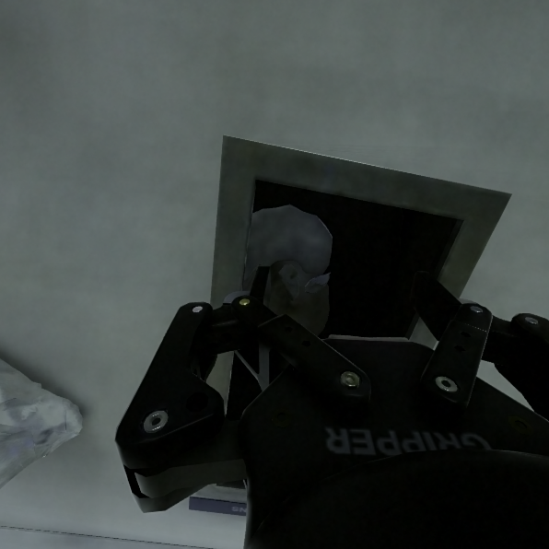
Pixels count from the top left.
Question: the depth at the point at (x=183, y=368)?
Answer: 82 millimeters.

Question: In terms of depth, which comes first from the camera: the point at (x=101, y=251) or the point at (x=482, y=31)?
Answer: That's the point at (x=482, y=31).

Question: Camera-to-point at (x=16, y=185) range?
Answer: 160 millimeters, roughly.

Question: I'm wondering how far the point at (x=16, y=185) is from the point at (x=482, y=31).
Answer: About 260 millimeters apart.

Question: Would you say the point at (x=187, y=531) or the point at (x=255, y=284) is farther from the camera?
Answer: My answer is the point at (x=187, y=531).

